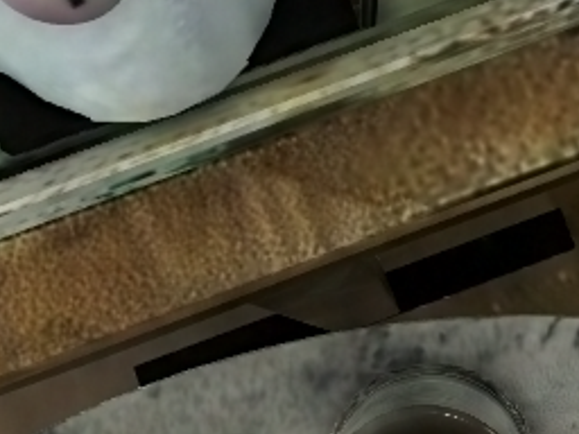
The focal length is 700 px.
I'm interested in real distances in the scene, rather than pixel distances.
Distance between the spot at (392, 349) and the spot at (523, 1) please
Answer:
7.2 inches
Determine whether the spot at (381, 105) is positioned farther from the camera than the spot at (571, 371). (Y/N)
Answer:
Y
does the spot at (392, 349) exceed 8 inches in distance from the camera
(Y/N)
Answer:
Y
